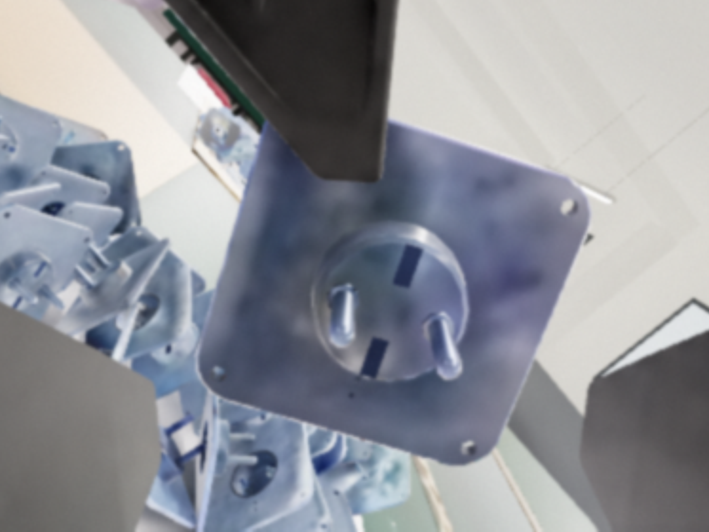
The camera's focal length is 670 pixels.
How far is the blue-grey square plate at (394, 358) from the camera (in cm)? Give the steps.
True size ≈ 6.5 cm
Opposite edges: (230, 236), (547, 330)
Size in the image = sqrt((547 - 230)^2 + (330 - 236)^2) = 331 px
Depth = focal length * true size / size in the image = 670 * 6.5 / 331 = 13.2 cm
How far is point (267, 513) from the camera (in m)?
0.344
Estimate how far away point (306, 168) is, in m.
0.126
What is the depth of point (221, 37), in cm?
11.4
